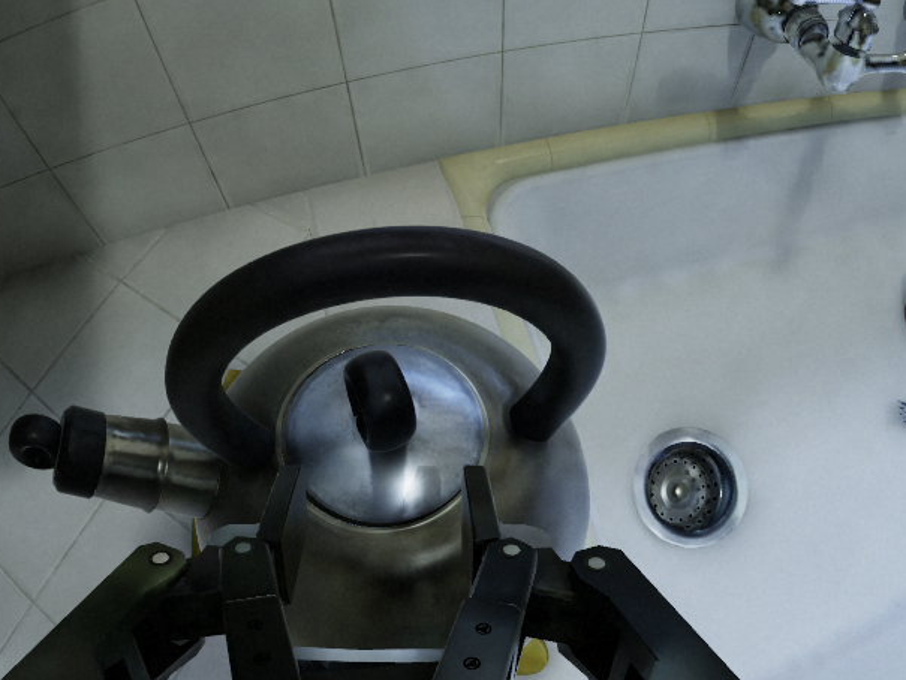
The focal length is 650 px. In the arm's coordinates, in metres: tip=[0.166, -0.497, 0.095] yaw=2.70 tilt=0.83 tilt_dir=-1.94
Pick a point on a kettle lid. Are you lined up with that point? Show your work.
Kettle lid: at (387, 454)
Spot straight below the gripper: (395, 516)
Gap right in the image ≈ -0.003 m
Gap up in the image ≈ 0.022 m
Image right, in the arm's axes = (cos(yaw), sin(yaw)) = (cos(2.70), sin(2.70)) = (-0.904, 0.427)
Image up, in the arm's axes = (-sin(yaw), cos(yaw)) = (-0.427, -0.904)
Move = gap right × image right + gap up × image up = -0.003 × (-0.904, 0.427) + 0.022 × (-0.427, -0.904) = (-0.007, -0.021) m
Target = tip + move = (0.166, -0.497) + (-0.007, -0.021) = (0.159, -0.518) m
Distance to move = √((-0.007)² + (-0.021)²) = 0.022 m
Lined up (within 0.02 m)? 0.022 ≥ 0.02, so no
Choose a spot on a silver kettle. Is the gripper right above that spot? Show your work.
Silver kettle: at (234, 480)
Spot straight below the gripper: (395, 516)
Gap right in the image ≈ -0.063 m
Gap up in the image ≈ 0.016 m
Image right, in the arm's axes = (cos(yaw), sin(yaw)) = (cos(2.70), sin(2.70)) = (-0.904, 0.427)
Image up, in the arm's axes = (-sin(yaw), cos(yaw)) = (-0.427, -0.904)
Move = gap right × image right + gap up × image up = -0.063 × (-0.904, 0.427) + 0.016 × (-0.427, -0.904) = (0.050, -0.041) m
Target = tip + move = (0.166, -0.497) + (0.050, -0.041) = (0.216, -0.538) m
Distance to move = √(0.050² + (-0.041)²) = 0.065 m
Lined up (within 0.02 m)? 0.065 ≥ 0.02, so no
